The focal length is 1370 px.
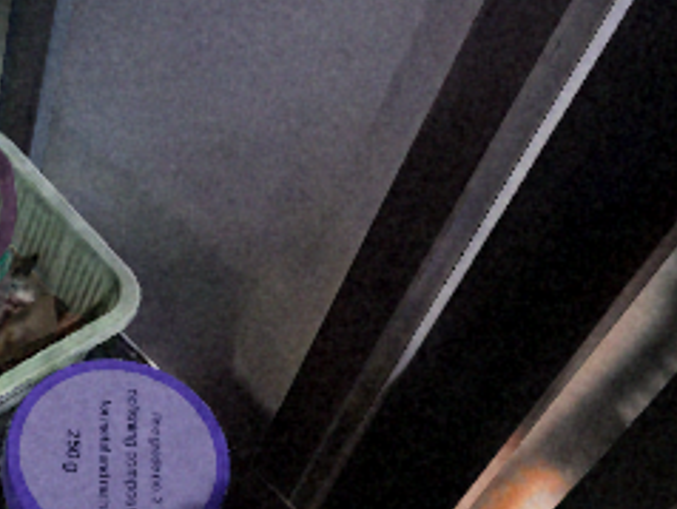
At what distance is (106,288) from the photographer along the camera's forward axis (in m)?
0.64

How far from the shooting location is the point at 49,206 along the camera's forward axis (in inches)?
25.47

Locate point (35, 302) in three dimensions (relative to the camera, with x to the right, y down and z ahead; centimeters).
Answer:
(-14.4, 2.3, 64.3)

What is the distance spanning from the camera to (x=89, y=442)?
1.847 feet

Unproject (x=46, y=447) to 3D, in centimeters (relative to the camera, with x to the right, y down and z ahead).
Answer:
(-12.0, 8.0, 55.5)

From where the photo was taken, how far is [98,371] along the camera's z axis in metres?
0.58

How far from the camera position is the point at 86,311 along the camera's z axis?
0.66 m

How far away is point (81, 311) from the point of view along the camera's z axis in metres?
0.66

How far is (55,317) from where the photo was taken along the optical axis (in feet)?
2.10

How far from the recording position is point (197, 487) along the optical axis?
566mm

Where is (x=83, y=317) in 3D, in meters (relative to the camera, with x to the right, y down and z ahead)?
(-0.124, 0.030, 0.658)

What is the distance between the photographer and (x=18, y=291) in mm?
652
